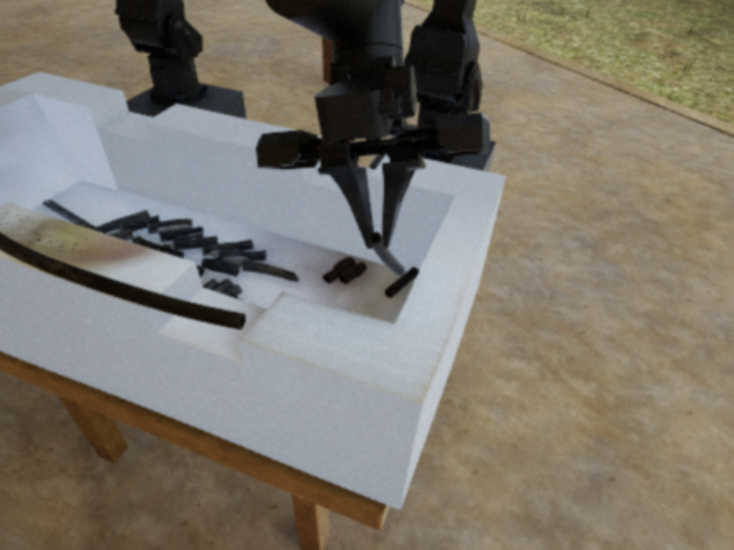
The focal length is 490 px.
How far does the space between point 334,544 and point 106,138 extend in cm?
63.6

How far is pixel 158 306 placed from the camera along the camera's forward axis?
1.125 feet

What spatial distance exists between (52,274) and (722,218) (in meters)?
1.603

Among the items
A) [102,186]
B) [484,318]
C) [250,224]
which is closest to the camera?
[250,224]

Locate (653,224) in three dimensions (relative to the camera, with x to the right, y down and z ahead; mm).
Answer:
(786, -138, 1346)

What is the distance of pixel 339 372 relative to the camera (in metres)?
0.315

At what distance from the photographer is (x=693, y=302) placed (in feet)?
3.680

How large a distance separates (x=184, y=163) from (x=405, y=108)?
0.358 m

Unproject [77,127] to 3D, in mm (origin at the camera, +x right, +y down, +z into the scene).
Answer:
(-362, -185, 622)

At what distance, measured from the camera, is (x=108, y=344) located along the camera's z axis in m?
0.412

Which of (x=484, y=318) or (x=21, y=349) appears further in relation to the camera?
(x=484, y=318)

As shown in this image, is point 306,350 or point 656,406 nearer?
point 306,350

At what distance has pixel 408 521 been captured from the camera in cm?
74.1

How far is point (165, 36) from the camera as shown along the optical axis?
68.7 centimetres

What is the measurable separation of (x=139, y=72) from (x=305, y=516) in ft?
6.457

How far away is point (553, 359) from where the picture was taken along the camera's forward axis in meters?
0.984

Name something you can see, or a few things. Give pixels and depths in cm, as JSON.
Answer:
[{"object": "long black tube", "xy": [12, 247], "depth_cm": 38.0}]

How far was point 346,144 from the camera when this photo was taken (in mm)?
394
